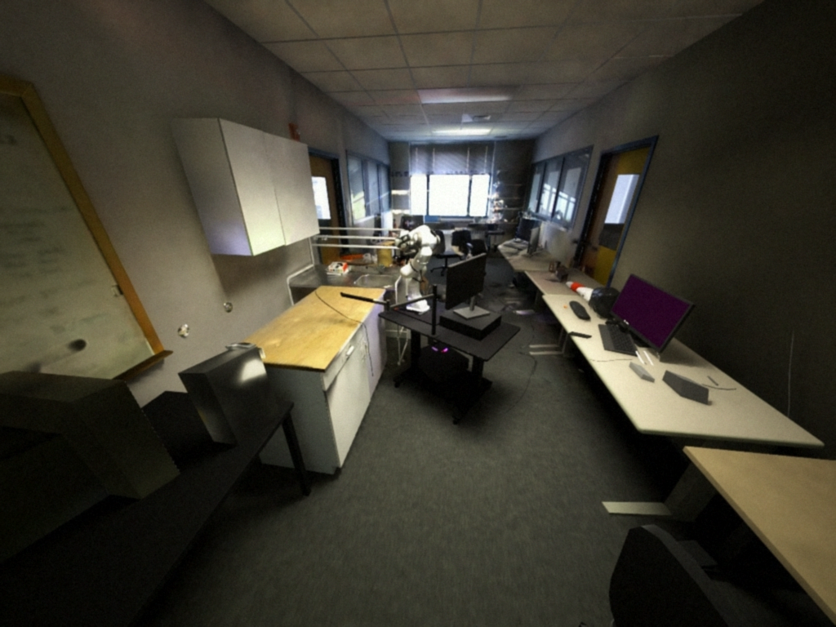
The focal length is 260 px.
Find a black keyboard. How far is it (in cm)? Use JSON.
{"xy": [611, 340], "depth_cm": 200.4}
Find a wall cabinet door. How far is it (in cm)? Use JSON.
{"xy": [247, 146], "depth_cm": 165.7}
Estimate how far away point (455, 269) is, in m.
1.695
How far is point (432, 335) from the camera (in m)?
2.038
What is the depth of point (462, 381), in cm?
253.1
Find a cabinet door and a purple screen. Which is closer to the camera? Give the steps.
Cabinet door: pixel (343, 419), depth ≈ 175.2 cm
Purple screen: pixel (638, 293), depth ≈ 200.8 cm
Comparison: 175.2 < 200.8
Closer to the camera: cabinet door
